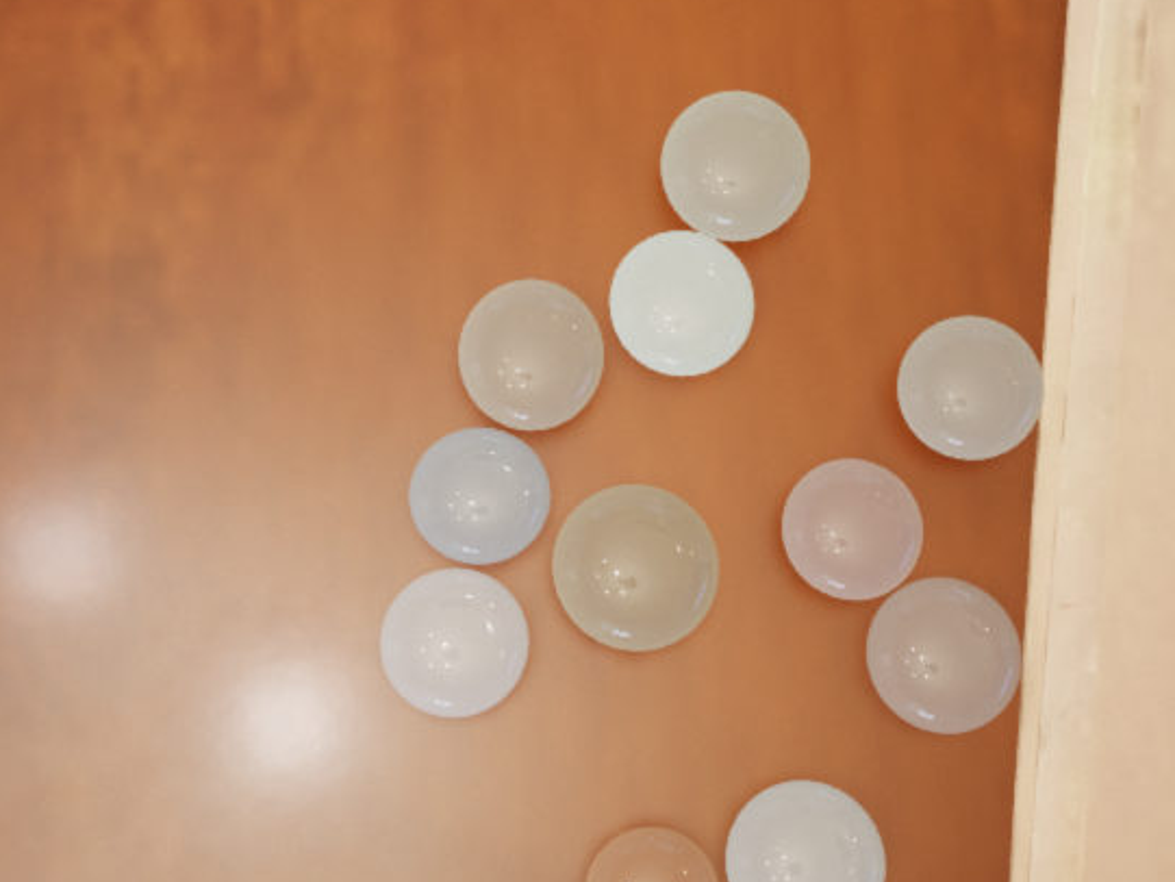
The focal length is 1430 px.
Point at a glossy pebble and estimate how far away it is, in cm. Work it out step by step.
Position in the image: (483, 654)
Edges: (401, 696), (507, 590)
Span in the image = sqrt((507 - 401)^2 + (696 - 590)^2) = 150 px
True span ≈ 1.9 cm
Depth = focal length * true span / span in the image = 1430 * 1.9 / 150 = 18.1 cm
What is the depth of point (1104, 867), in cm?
18.0
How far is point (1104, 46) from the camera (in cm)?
20.0
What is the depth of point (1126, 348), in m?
0.192
